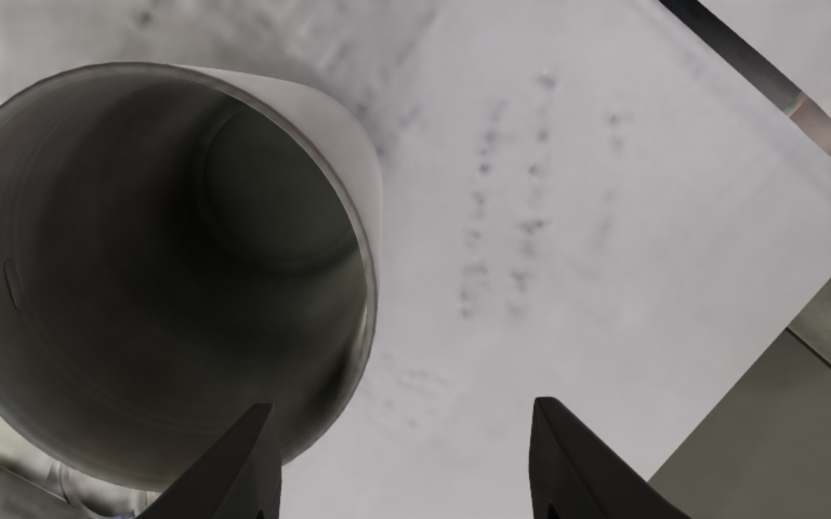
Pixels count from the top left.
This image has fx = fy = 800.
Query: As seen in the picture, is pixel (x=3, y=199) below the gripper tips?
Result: No.
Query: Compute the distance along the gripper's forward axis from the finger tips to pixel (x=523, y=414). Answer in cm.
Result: About 11.3 cm.
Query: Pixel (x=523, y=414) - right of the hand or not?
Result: Yes.
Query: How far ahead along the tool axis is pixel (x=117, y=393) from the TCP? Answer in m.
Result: About 0.054 m.
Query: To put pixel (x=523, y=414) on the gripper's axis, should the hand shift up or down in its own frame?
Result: Down.
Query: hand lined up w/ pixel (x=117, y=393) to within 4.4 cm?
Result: No.
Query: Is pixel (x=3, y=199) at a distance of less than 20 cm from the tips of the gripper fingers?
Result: Yes.
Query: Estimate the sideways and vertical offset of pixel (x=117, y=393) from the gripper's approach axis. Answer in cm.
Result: Left by 6.5 cm / down by 3.8 cm.
